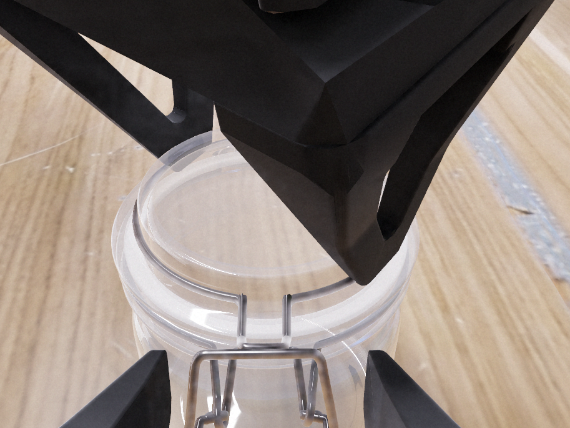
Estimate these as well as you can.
[request] Could you estimate how far the surface at (85, 63) is from the camera in inches? A rough figure will do.
[reply] 6 inches
[request] How far would I have to move to get from the surface at (519, 113) to the surface at (353, 262) in a straight line in inches? A rough figure will do.
[reply] 11 inches
[request] Give me the direct distance from the surface at (262, 78) to the surface at (49, 45). I need it in inches. A rough figure will do.
[reply] 3 inches
[request] What's the distance to the surface at (353, 262) from the camera position in inches? A rough figure will do.
[reply] 5 inches
[request] The surface at (519, 113) closer than the surface at (359, 11)? (Y/N)
[reply] N
[request] What's the distance to the surface at (408, 40) from the camera position in inches? A rough figure will do.
[reply] 3 inches
